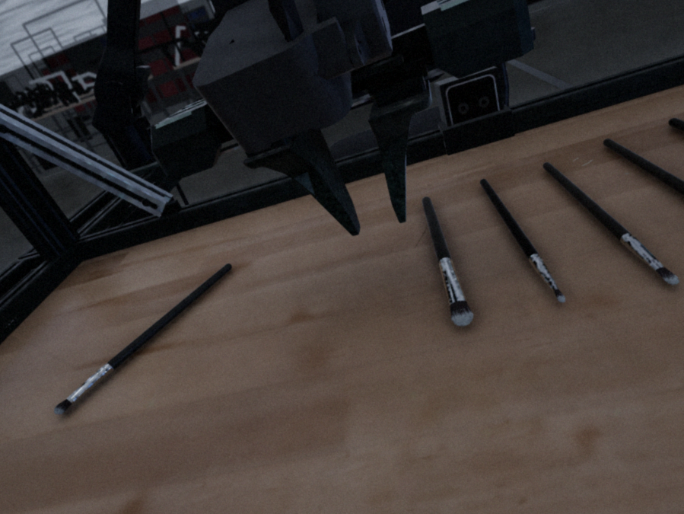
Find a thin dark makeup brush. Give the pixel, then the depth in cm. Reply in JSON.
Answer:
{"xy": [145, 336], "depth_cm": 28.0}

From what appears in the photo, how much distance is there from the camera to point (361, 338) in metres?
0.222

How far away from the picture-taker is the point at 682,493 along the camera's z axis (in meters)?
0.124

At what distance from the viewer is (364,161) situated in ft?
1.283

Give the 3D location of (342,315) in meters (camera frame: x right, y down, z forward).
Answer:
(0.000, 0.033, 0.242)

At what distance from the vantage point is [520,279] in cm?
22.0

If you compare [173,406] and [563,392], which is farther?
[173,406]

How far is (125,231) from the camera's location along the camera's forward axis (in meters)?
0.435

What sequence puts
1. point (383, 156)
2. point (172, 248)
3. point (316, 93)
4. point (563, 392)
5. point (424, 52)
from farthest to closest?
1. point (172, 248)
2. point (383, 156)
3. point (424, 52)
4. point (563, 392)
5. point (316, 93)

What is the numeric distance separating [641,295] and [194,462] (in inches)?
8.28

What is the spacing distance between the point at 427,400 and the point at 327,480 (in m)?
0.050

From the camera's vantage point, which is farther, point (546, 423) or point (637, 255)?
point (637, 255)

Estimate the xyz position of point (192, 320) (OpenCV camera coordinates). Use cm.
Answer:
(-10.1, 4.3, 28.8)

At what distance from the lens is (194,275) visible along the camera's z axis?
0.345 m

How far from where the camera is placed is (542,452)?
14.6 cm

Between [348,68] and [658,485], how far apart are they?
0.521 feet

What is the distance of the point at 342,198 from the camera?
0.248 metres

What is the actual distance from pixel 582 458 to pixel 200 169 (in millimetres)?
203
